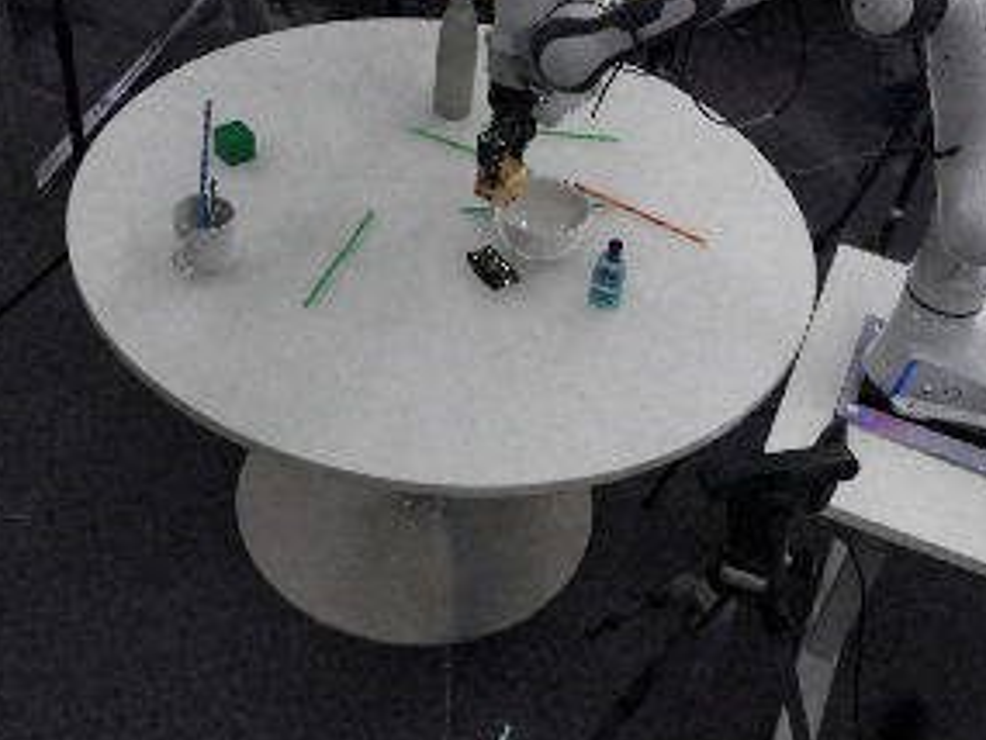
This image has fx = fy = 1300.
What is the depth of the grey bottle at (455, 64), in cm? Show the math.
Physical span ≈ 20.8 cm
Edge pixels: (451, 120), (460, 4)
Apparent span = sqrt((460 - 451)^2 + (120 - 4)^2) = 116 px
Distance from the camera = focal length * physical span / apparent span = 1300 * 20.8 / 116 = 233.1 cm
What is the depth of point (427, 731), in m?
2.26
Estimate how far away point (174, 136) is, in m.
2.17
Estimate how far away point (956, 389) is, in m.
1.84
